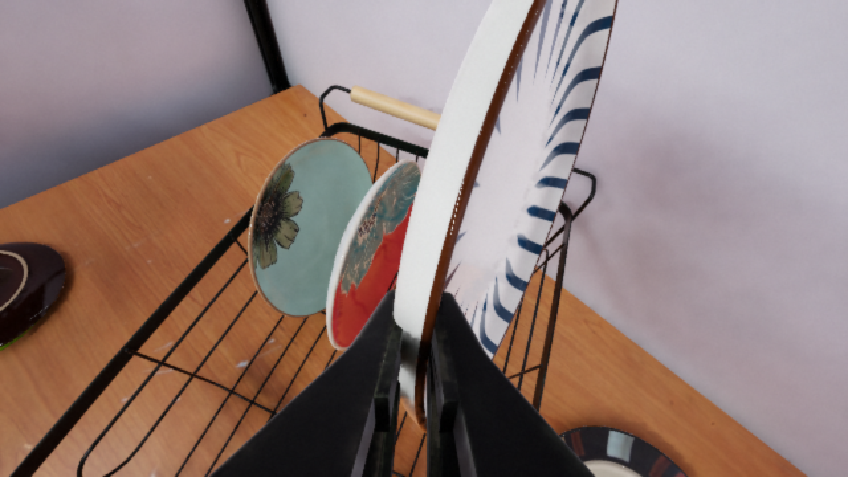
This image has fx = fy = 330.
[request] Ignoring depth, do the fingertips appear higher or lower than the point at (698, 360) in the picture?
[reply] higher
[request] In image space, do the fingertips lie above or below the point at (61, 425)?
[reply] above
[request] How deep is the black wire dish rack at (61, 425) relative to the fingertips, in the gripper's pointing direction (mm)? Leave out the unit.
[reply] 37
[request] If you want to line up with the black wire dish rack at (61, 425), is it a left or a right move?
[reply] left
